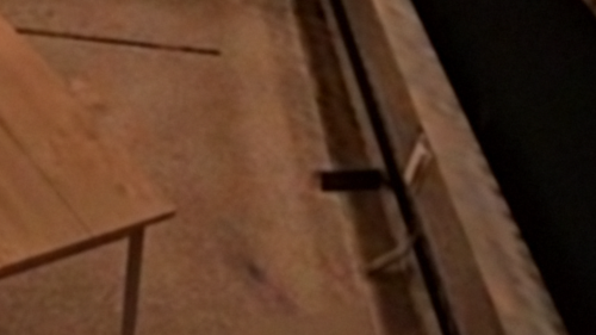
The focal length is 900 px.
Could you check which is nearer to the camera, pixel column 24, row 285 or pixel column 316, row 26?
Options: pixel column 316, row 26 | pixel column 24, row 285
pixel column 24, row 285
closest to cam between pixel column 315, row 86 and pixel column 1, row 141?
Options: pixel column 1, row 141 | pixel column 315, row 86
pixel column 1, row 141
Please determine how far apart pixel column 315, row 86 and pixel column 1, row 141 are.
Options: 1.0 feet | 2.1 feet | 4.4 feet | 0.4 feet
4.4 feet
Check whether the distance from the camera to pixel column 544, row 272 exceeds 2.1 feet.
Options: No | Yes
Yes
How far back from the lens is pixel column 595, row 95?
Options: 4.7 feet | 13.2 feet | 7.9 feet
4.7 feet
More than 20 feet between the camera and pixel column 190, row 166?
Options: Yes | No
No
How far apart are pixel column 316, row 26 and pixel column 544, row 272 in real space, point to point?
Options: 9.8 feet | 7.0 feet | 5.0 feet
5.0 feet
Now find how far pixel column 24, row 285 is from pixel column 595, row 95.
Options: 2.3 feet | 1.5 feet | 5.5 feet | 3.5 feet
3.5 feet
